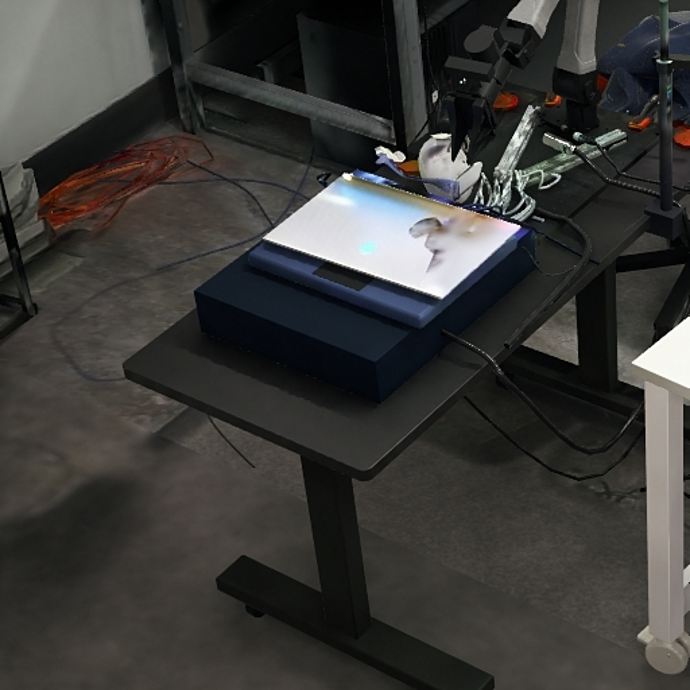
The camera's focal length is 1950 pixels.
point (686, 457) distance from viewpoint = 14.1ft
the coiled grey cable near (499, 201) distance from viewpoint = 12.4ft
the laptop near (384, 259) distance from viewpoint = 11.4ft
